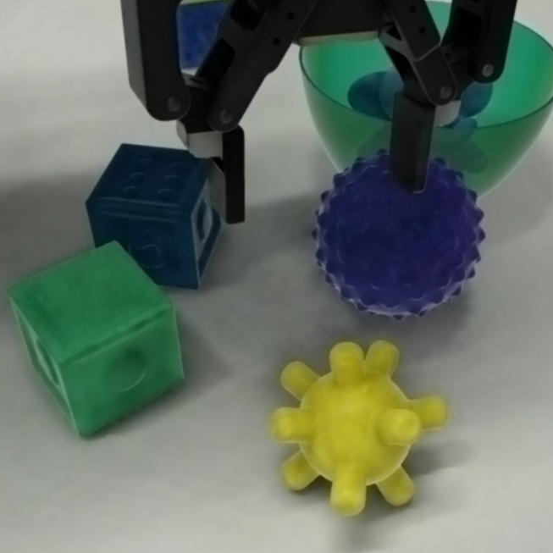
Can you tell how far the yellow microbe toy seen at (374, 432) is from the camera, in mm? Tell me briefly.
Approximately 307 millimeters.
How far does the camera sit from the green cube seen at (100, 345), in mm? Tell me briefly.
The camera is 337 millimeters from the green cube seen at (100, 345).
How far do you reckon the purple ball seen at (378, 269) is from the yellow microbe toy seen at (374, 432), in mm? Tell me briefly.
86 millimeters or so.
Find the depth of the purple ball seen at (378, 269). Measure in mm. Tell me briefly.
Depth: 365 millimeters.
